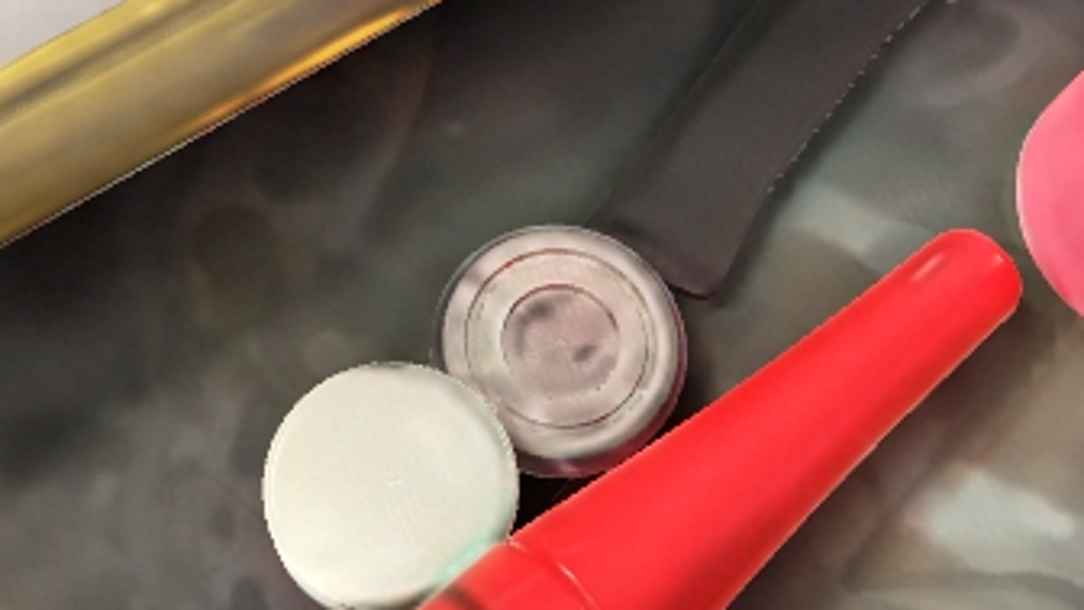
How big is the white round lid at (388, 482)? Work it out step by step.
Actual size ~ 3.9 cm
Edges: (290, 571), (481, 400)
Size in pixels = sqrt((481 - 290)**2 + (571 - 400)**2) = 256 px
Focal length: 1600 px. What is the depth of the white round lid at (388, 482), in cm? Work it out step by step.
Distance from the camera = focal length * actual size / size in pixels = 1600 * 3.9 / 256 = 24.4 cm
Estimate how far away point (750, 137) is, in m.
0.288
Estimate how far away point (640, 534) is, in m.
0.235
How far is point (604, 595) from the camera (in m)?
0.229
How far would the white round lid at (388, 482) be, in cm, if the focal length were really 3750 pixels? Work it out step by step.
Distance from the camera = focal length * actual size / size in pixels = 3750 * 3.9 / 256 = 57.1 cm
